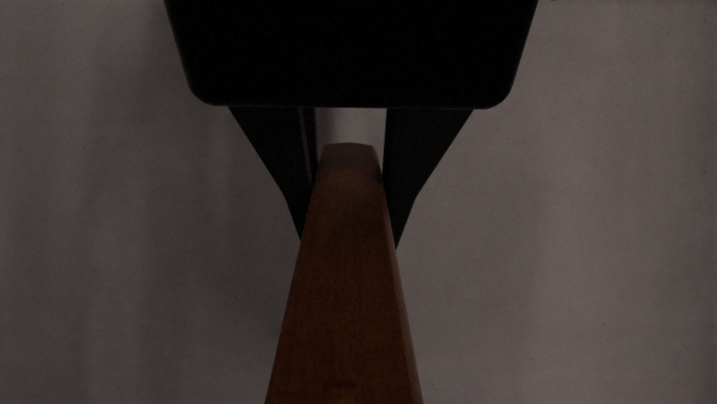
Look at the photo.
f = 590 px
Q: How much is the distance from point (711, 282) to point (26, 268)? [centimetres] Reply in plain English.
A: Point (711, 282) and point (26, 268) sit about 33.4 centimetres from each other.
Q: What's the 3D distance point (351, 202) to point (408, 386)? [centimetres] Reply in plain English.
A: A string stretched from point (351, 202) to point (408, 386) would measure 7.7 centimetres.
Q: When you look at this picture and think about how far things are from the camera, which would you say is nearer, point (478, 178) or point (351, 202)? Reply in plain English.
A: Between point (478, 178) and point (351, 202), the lens is nearest to point (351, 202).
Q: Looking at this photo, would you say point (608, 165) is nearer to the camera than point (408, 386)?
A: No.
